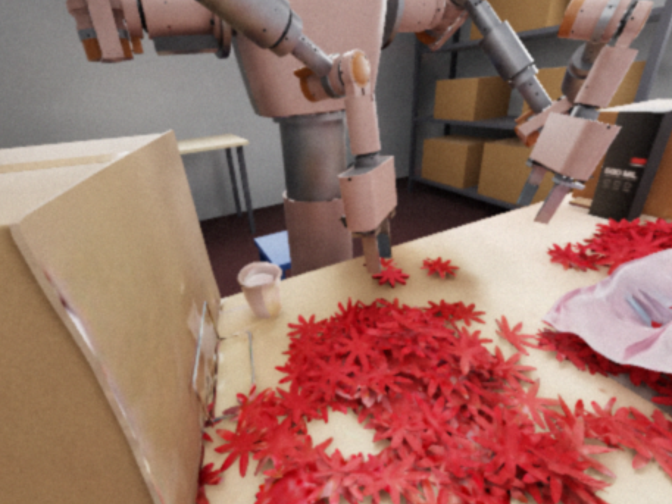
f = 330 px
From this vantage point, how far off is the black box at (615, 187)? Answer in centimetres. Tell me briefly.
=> I'd estimate 78.3 centimeters.
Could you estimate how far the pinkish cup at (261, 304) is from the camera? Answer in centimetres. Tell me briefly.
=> 50.8 centimeters.
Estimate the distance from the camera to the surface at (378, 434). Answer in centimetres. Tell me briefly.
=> 35.1 centimeters.
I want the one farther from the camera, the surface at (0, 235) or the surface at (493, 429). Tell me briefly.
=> The surface at (493, 429) lies farther out.
